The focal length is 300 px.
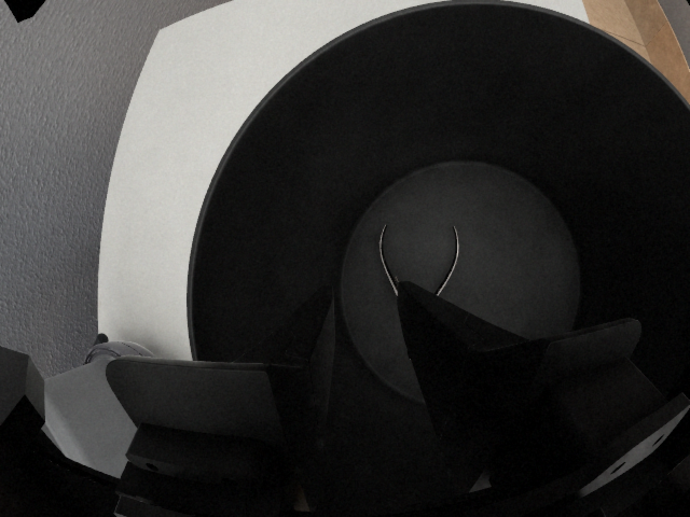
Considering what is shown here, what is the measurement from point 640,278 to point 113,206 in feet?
1.72

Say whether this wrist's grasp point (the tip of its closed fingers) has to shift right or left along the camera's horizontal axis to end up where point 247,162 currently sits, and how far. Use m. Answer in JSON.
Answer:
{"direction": "left", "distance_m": 0.040}

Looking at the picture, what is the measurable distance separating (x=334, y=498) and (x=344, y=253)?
0.17 m

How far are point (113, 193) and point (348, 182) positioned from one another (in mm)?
350

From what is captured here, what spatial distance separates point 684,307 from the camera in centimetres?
7.3

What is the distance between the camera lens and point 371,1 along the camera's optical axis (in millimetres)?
228

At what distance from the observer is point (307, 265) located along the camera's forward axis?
181mm

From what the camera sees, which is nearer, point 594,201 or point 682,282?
point 682,282

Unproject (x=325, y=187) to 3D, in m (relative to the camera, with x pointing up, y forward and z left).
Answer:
(0.037, 0.158, 0.011)

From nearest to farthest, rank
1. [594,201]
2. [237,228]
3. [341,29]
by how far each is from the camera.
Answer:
[237,228], [594,201], [341,29]

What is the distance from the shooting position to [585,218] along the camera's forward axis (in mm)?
158

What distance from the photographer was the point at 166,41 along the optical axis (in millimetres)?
312

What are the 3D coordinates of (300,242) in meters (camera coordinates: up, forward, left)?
(0.008, 0.163, 0.024)

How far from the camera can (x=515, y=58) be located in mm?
88

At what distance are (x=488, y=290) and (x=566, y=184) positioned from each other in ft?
0.30

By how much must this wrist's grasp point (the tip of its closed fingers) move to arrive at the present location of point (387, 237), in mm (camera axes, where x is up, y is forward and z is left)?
(29, 109, -23)

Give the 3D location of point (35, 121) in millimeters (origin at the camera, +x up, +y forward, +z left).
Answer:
(196, 237, 442)

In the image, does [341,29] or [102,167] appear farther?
[102,167]

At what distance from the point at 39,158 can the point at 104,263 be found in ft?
0.65

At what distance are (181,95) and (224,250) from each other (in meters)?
0.31

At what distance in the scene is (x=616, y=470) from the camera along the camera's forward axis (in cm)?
2.4

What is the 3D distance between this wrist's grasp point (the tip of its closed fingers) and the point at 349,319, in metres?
0.12

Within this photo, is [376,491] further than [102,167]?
No

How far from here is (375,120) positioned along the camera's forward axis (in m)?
0.13

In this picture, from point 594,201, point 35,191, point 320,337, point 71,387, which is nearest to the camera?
point 320,337

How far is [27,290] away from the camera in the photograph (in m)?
0.27

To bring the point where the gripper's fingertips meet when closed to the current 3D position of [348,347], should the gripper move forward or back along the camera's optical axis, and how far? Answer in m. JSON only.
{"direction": "forward", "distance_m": 0.108}
